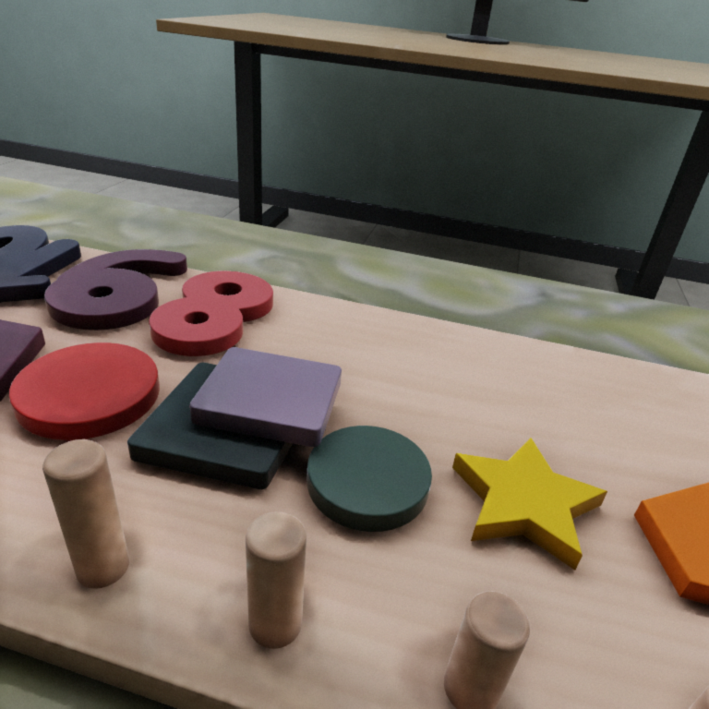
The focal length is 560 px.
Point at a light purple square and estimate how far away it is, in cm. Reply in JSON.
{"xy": [241, 390], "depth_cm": 15.1}
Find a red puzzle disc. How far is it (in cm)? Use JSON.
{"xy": [103, 379], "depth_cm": 16.0}
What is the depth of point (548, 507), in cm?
13.4
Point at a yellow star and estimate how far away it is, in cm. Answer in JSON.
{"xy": [556, 500], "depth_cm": 13.6}
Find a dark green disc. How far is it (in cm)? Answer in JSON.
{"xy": [366, 461], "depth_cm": 14.1}
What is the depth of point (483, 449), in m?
0.16
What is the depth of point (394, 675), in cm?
10.4
